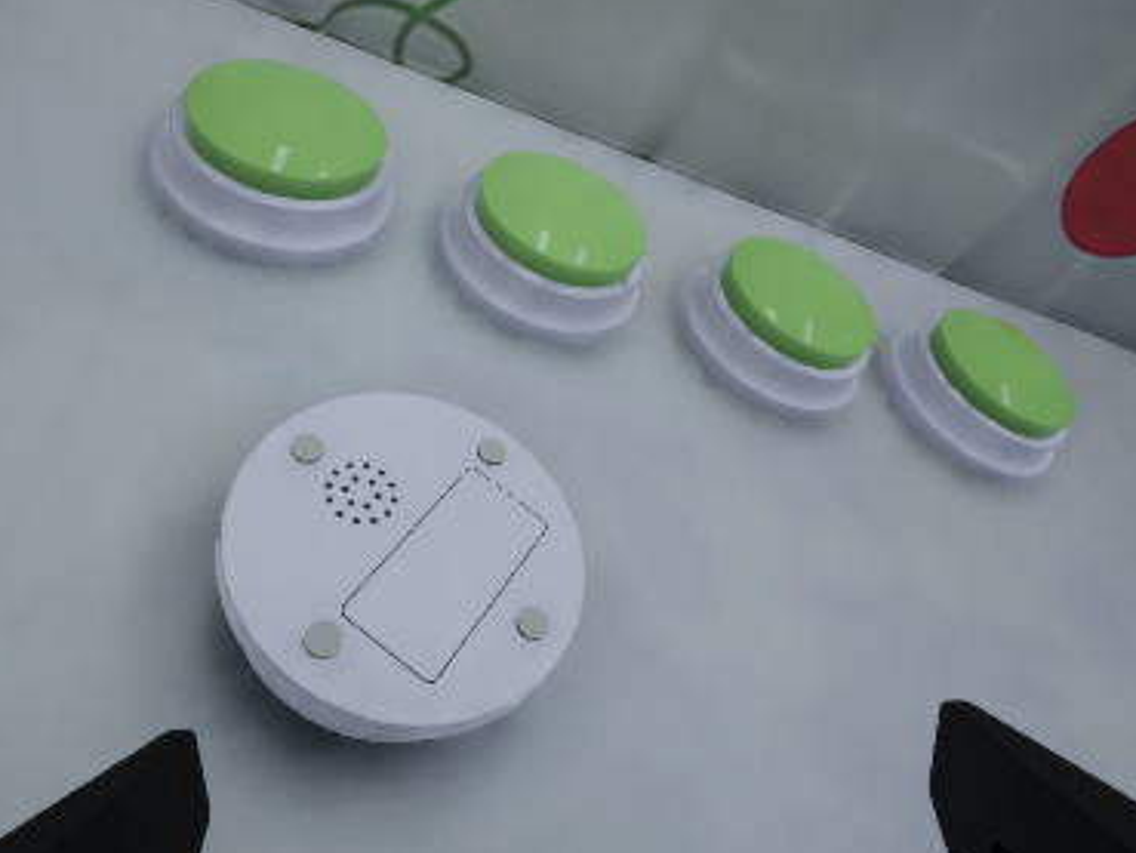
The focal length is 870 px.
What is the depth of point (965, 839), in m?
0.095
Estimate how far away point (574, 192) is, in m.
0.331
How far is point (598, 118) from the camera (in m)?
0.450
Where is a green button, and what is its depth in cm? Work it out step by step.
Location: (318, 155)
Edges: (163, 125), (393, 202)
Size in the image = √((393 - 163)² + (202 - 125)²) = 243 px
True size ≈ 8.4 cm
Depth = focal length × true size / size in the image = 870 × 8.4 / 243 = 30.1 cm
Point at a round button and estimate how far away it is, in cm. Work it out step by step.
Location: (447, 620)
Edges: (267, 437), (526, 695)
Size in the image = √((526 - 267)² + (695 - 437)²) = 366 px
True size ≈ 8.5 cm
Depth = focal length × true size / size in the image = 870 × 8.5 / 366 = 20.2 cm
